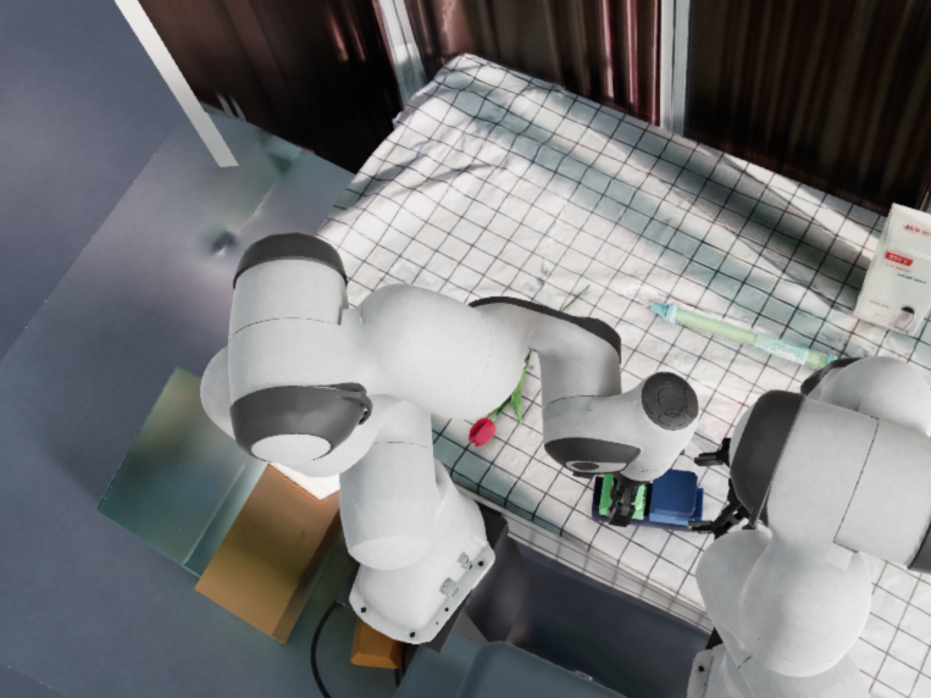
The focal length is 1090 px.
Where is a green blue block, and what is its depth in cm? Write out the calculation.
Pixel: (668, 500)
Edge pixels: (670, 523), (676, 469)
Apparent span = √((676 - 670)² + (523 - 469)²) = 54 px
True span ≈ 7.8 cm
Depth = focal length × true span / apparent span = 1090 × 7.8 / 54 = 157.4 cm
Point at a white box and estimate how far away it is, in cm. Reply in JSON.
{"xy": [902, 298], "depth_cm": 162.5}
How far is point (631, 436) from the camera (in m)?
1.224
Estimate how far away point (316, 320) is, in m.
0.972
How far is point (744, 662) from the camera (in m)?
1.141
